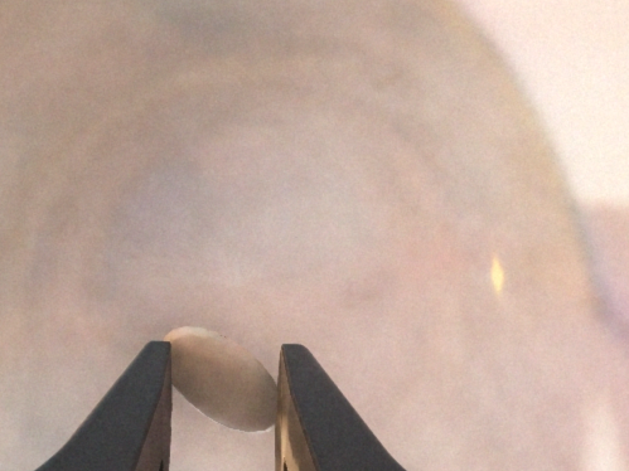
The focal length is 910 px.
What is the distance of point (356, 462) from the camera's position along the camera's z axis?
0.081m

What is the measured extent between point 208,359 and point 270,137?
47 mm

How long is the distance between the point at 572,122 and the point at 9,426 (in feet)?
0.311

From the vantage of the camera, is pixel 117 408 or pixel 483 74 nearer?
pixel 117 408

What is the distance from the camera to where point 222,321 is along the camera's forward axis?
0.149 metres

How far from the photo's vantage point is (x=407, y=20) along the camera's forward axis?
5.10 inches

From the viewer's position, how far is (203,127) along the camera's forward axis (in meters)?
0.145

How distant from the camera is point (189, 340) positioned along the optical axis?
4.36 inches

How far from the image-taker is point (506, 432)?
0.143 m

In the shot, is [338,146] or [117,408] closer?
[117,408]

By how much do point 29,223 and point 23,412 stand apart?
30mm

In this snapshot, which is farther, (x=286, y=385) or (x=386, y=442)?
(x=386, y=442)

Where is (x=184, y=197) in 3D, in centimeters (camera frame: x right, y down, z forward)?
(-2.1, -0.6, 14.6)

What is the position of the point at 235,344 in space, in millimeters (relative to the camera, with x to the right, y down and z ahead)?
(-10, 13, 112)

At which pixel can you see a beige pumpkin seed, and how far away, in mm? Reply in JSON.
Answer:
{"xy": [223, 377], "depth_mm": 113}

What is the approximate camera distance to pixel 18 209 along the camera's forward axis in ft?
0.456

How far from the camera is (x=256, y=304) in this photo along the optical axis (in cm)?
15.0
